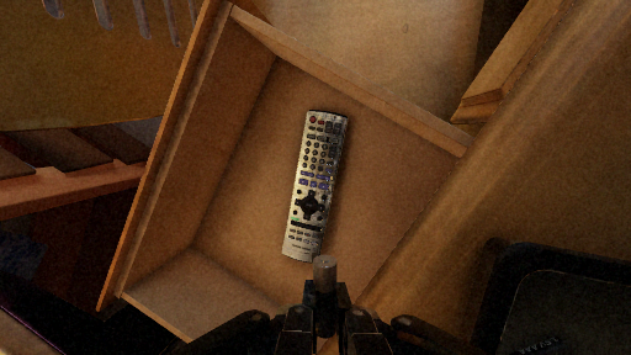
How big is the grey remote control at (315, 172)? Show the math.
True span ≈ 19.3 cm
Endpoints: (298, 259), (328, 111)
Span in pixels = √((328 − 298)² + (259 − 111)²) = 151 px
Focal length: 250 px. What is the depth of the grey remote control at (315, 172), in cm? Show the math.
Depth = focal length × true span ÷ span in pixels = 250 × 19.3 ÷ 151 = 32.0 cm
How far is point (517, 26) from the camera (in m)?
0.217
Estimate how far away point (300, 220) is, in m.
0.322
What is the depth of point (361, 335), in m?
0.086
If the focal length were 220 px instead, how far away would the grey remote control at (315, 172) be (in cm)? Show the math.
Depth = focal length × true span ÷ span in pixels = 220 × 19.3 ÷ 151 = 28.1 cm
